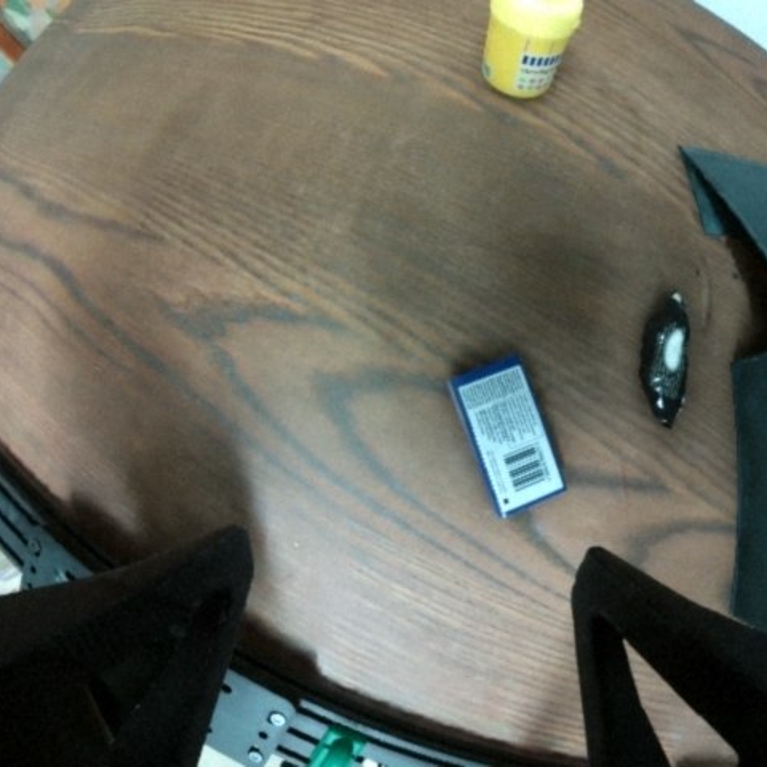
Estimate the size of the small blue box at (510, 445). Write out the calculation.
Physical size ≈ 7.5 cm
Opposite edges: (482, 367), (532, 504)
Size in pixels = √((532 - 482)² + (504 - 367)²) = 146 px
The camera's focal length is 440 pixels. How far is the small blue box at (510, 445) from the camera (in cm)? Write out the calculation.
Distance from the camera = focal length × physical size / size in pixels = 440 × 7.5 / 146 = 22.6 cm
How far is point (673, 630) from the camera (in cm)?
4.8
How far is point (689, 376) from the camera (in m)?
0.238
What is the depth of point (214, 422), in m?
0.241
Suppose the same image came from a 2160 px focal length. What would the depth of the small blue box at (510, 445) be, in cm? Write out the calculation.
Distance from the camera = focal length × physical size / size in pixels = 2160 × 7.5 / 146 = 111.0 cm
